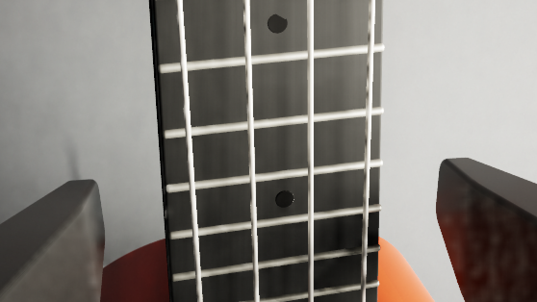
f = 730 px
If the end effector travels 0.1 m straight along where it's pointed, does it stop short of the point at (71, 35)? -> No.
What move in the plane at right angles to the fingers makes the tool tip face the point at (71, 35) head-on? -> Left: 0.04 m, up: 0.01 m.
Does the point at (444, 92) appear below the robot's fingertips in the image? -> No.
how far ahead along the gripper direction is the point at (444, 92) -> 0.08 m.
